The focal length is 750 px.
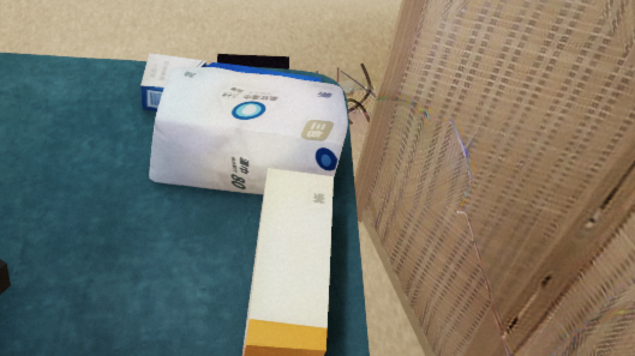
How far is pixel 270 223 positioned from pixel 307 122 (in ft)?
0.41

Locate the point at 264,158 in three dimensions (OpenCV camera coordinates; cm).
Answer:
(-5.8, -2.1, 82.1)

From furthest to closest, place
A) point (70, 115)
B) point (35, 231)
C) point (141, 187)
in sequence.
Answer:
point (70, 115), point (141, 187), point (35, 231)

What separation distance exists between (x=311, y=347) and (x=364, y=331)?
11.1 cm

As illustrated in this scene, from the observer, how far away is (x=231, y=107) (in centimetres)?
80.5

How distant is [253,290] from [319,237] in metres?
0.09

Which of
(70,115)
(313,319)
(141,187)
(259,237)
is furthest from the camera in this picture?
(70,115)

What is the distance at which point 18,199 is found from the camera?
32.18 inches

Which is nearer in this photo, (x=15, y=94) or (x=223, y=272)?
(x=223, y=272)

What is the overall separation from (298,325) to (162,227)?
0.22 m

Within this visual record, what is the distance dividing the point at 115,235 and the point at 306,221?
0.21 meters

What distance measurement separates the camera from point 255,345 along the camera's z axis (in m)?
0.67

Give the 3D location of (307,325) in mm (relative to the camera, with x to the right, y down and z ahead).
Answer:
(-9, 136, 690)

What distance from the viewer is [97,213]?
82.0 cm

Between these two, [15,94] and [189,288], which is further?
[15,94]

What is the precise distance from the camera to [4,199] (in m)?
0.81

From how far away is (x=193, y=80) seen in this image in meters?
0.83

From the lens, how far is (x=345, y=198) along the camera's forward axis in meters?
0.89

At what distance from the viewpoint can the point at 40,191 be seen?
829mm

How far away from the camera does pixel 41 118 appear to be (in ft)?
2.95

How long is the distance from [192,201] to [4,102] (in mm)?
278

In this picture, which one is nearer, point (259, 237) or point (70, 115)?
point (259, 237)

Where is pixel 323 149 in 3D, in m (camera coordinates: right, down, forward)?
(0.006, -0.031, 0.809)
